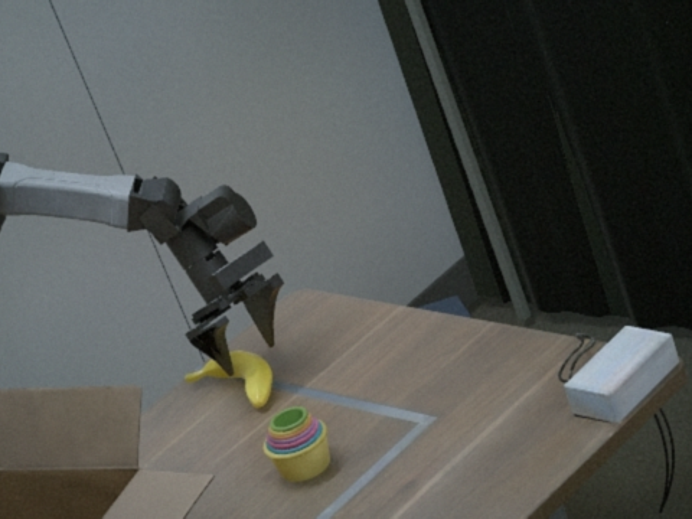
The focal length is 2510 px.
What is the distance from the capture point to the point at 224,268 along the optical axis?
3.35m

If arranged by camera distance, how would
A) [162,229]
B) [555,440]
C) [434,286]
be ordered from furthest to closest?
1. [434,286]
2. [162,229]
3. [555,440]

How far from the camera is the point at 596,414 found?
3.10m

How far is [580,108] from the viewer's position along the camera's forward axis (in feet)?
15.59

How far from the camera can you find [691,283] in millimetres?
4834

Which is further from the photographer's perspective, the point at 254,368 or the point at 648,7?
the point at 648,7

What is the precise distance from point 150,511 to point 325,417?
0.39 metres

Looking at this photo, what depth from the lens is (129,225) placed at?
339.9cm

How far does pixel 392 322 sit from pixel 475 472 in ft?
1.48

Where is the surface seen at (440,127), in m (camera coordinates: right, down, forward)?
(0.192, -0.268, 5.086)

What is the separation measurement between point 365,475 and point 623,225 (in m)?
1.80

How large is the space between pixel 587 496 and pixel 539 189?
2.259ft

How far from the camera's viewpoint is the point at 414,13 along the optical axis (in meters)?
4.89

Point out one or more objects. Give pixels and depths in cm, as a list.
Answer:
- white box (600, 397): 307.2 cm
- large yellow stacking cup (315, 456): 318.6 cm
- yellow banana (260, 376): 341.2 cm
- green stacking cup (281, 421): 321.5 cm

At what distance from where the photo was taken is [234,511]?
319.3cm

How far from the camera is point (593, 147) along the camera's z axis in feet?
15.71

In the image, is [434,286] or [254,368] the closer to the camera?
[254,368]

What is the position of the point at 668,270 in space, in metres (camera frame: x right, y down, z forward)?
(0.625, 0.021, 4.859)
